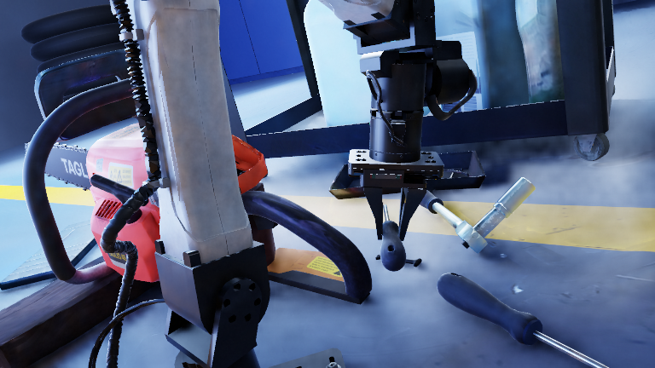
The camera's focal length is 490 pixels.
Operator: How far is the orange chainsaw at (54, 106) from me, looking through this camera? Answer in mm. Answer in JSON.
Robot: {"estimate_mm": 632}
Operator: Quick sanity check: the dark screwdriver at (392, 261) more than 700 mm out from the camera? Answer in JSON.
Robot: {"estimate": false}
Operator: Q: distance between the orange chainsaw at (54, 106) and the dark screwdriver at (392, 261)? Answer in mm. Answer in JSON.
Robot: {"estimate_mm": 477}
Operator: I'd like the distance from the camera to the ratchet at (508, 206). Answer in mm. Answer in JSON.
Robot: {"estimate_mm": 560}
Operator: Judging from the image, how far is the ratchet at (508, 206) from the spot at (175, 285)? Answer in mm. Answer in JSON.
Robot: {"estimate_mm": 379}
